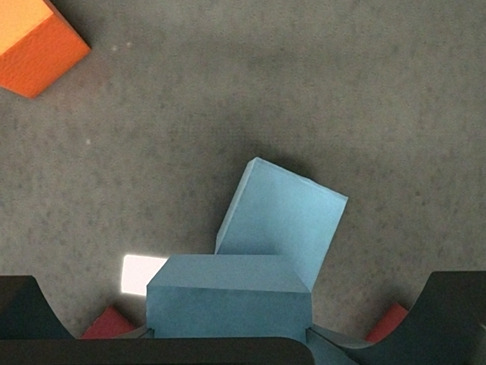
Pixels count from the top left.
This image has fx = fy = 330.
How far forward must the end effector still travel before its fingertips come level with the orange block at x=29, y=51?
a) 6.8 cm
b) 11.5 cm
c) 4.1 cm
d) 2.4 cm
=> b)
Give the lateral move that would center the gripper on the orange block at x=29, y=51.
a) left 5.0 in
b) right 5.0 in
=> a)
